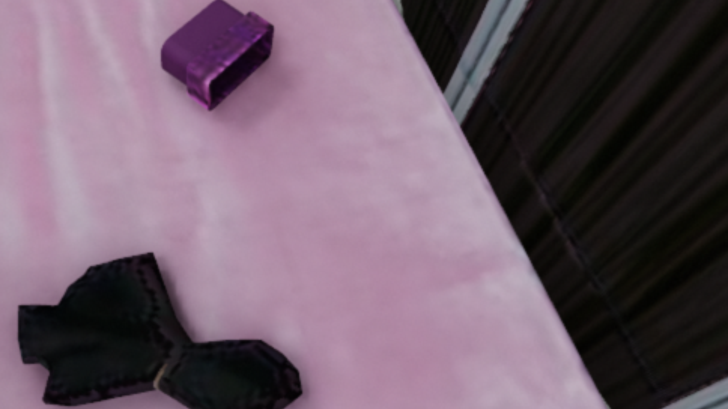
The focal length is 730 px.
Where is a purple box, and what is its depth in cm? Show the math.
Location: (208, 39)
Edges: (181, 82), (256, 13)
Span in pixels = sqrt((256 - 181)**2 + (82 - 13)**2) = 102 px
Actual span ~ 6.7 cm
Distance = focal length * actual span / span in pixels = 730 * 6.7 / 102 = 48.0 cm
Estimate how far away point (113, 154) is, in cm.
44.5
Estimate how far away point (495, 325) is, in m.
0.451
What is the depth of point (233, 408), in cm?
36.7
